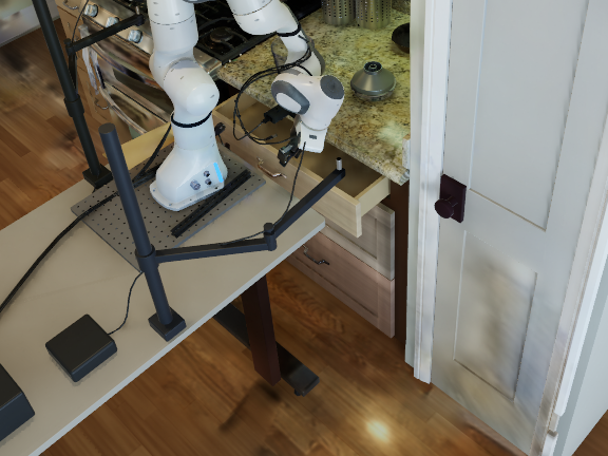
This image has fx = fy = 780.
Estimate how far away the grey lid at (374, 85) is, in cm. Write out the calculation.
Physical size ≈ 12.0 cm
Opposite edges: (359, 69), (387, 98)
Apparent size = √((387 − 359)² + (98 − 69)²) = 40 px
Depth = focal length × physical size / apparent size = 780 × 12.0 / 40 = 234.0 cm
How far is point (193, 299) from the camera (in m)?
1.90
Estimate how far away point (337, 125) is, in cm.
225.1
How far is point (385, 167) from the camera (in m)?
2.10
